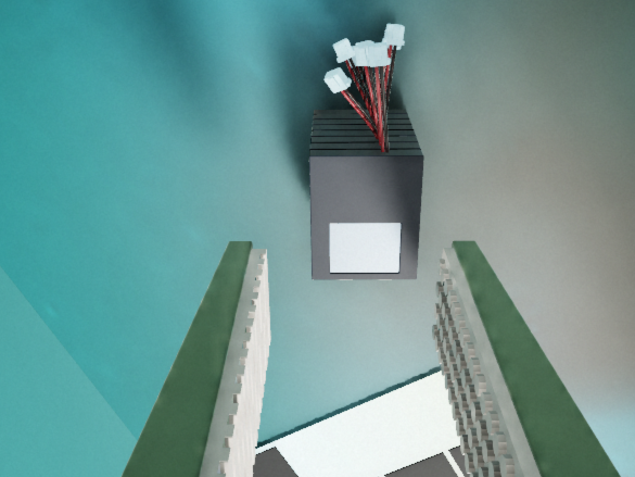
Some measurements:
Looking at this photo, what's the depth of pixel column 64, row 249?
Estimated at 7.7 inches.
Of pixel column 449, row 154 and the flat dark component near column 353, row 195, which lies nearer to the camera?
Closer: the flat dark component near column 353, row 195
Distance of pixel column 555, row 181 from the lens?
Somewhere near 7.2 inches.
